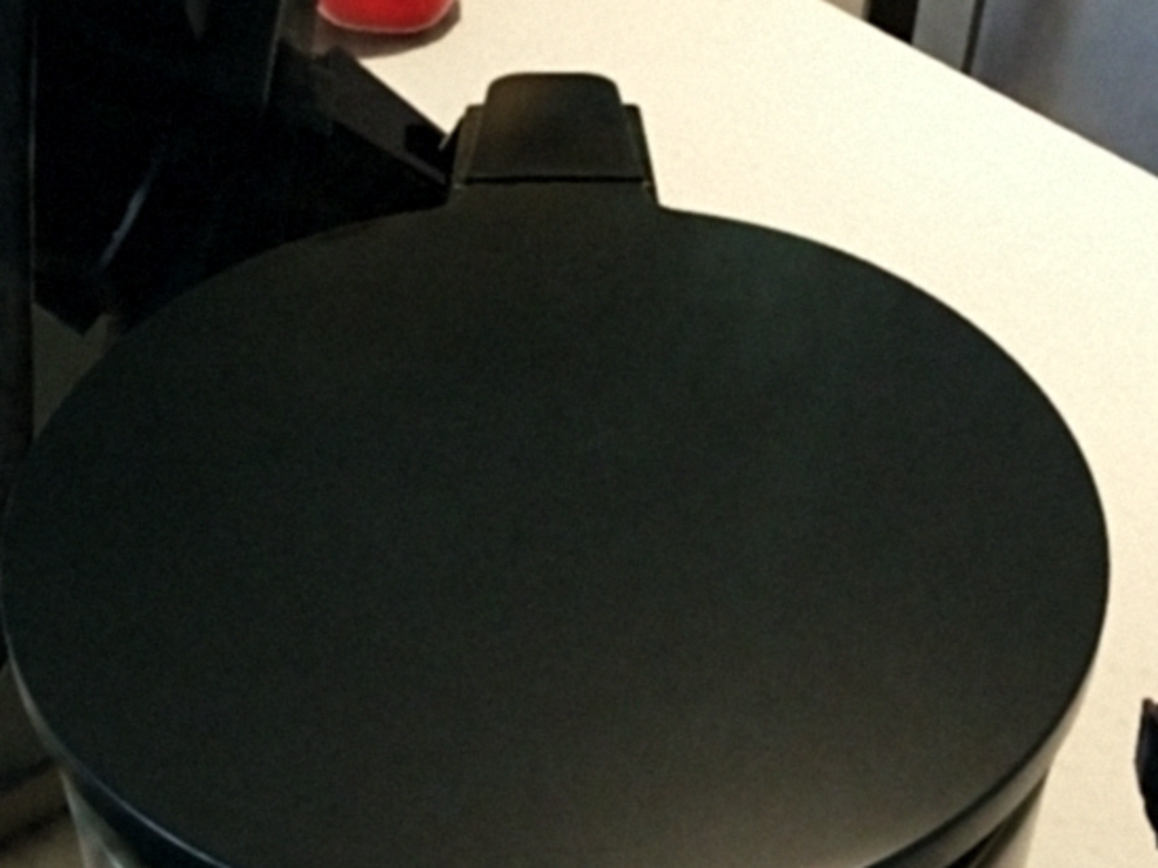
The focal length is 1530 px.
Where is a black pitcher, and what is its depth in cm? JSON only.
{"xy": [629, 803], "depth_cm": 12.8}
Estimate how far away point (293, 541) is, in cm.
15.2
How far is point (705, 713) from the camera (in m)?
0.14
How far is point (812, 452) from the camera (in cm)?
16.3
